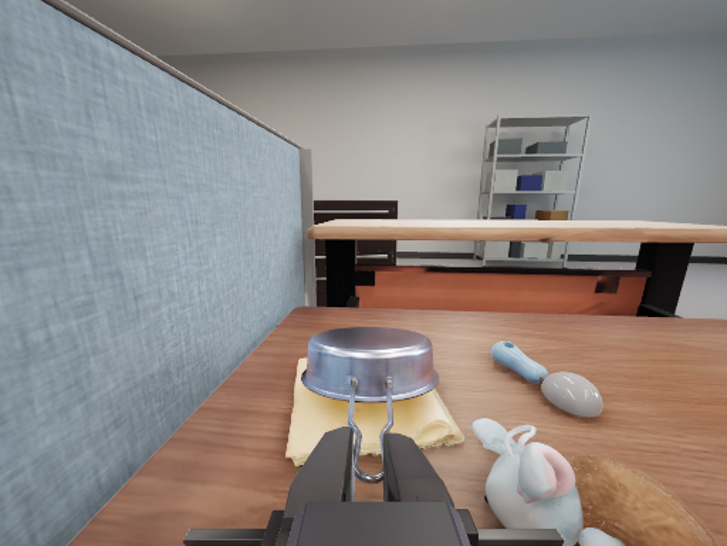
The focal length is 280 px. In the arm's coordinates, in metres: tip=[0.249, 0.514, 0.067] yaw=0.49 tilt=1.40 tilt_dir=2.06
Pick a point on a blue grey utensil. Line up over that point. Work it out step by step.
Blue grey utensil: pixel (588, 400)
Going straight down, the gripper lands at: (368, 530)
Gap right in the picture ≈ 0.148 m
Gap up in the picture ≈ 0.069 m
Picture right, in the arm's axes = (cos(yaw), sin(yaw)) = (cos(0.49), sin(0.49)) = (0.882, 0.471)
Picture up, in the arm's axes = (-sin(yaw), cos(yaw)) = (-0.471, 0.882)
Move = gap right × picture right + gap up × picture up = 0.148 × (0.882, 0.471) + 0.069 × (-0.471, 0.882) = (0.098, 0.131) m
New position = tip + move = (0.249, 0.514) + (0.098, 0.131) = (0.347, 0.645) m
Length of the move = √(0.098² + 0.131²) = 0.164 m
Lined up before the move (within 0.02 m)? 0.164 ≥ 0.02, so no
